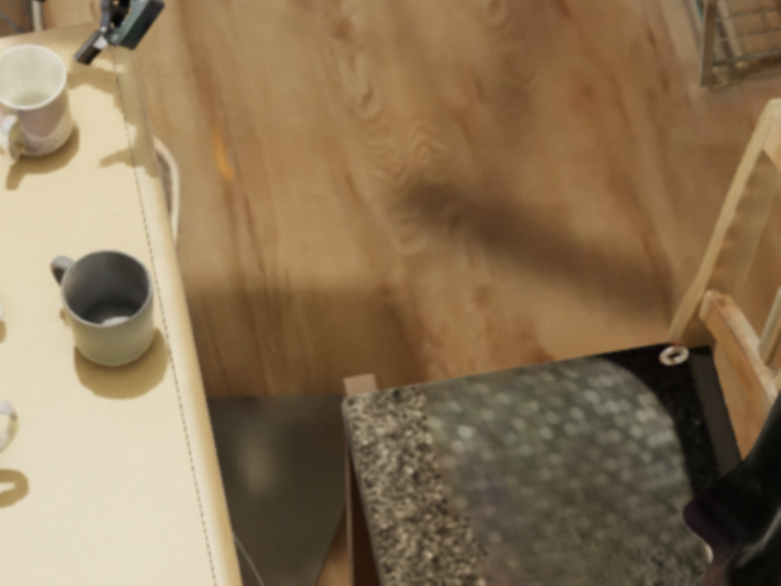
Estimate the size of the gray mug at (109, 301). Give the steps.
Physical size ~ 11.7 cm
Edge pixels: (93, 251), (130, 361)
Size in pixels = sqrt((130 - 93)**2 + (361 - 251)**2) = 116 px
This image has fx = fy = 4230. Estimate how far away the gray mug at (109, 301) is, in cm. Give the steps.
Distance from the camera = focal length * physical size / size in pixels = 4230 * 11.7 / 116 = 426.6 cm
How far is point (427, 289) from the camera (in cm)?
510.8
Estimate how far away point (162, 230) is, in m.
4.27
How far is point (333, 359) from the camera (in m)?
5.06
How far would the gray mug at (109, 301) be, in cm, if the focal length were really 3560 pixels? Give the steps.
Distance from the camera = focal length * physical size / size in pixels = 3560 * 11.7 / 116 = 359.1 cm
